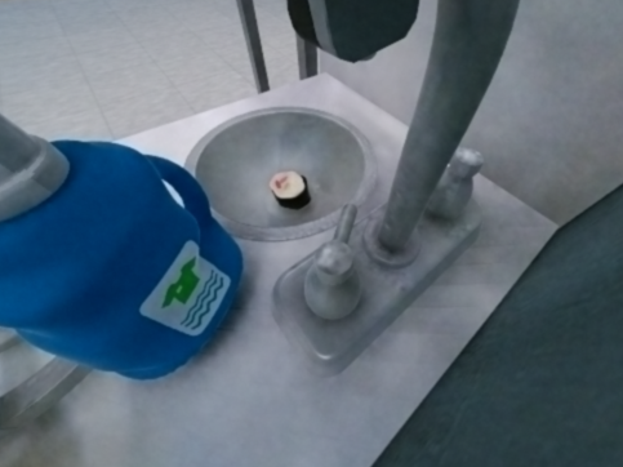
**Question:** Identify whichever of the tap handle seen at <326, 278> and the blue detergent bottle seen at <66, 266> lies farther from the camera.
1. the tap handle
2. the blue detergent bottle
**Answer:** 1

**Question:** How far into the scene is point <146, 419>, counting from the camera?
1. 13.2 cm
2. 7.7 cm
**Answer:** 1

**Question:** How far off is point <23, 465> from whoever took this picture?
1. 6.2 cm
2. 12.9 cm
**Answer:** 2

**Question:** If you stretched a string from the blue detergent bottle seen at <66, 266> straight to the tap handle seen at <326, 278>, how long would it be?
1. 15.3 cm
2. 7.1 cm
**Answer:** 2

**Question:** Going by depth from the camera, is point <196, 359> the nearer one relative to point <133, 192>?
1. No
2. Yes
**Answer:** 1

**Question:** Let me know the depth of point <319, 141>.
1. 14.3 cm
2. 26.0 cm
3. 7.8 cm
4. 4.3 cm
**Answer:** 2

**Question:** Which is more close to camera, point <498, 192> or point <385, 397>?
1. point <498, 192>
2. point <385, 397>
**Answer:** 2

